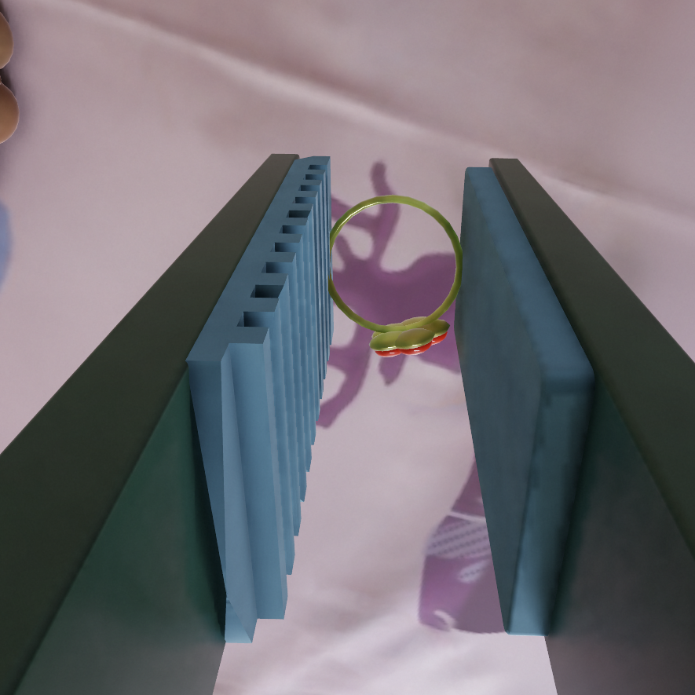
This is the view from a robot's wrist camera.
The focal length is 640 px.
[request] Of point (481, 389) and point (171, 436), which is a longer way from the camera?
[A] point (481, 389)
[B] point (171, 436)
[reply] A
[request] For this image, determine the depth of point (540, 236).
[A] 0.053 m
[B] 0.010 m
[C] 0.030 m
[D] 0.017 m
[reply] A
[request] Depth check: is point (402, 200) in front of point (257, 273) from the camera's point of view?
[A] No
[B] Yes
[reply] A
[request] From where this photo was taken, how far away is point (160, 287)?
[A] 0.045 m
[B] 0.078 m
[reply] A
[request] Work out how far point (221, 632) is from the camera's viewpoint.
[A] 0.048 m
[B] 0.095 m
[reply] A
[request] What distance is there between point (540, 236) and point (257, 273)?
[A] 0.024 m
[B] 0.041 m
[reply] A
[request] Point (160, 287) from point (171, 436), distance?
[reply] 0.014 m
